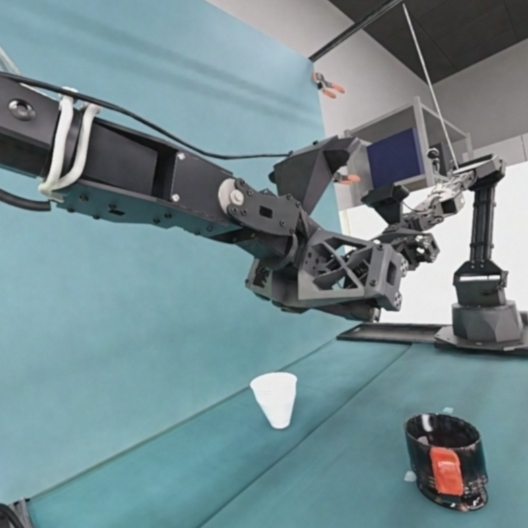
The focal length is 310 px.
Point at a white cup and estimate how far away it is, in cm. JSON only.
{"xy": [278, 407], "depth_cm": 51.0}
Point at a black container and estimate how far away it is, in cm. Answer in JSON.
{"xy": [453, 455], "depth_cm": 30.0}
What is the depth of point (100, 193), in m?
0.17
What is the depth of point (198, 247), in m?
0.71
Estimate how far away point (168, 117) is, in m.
0.70
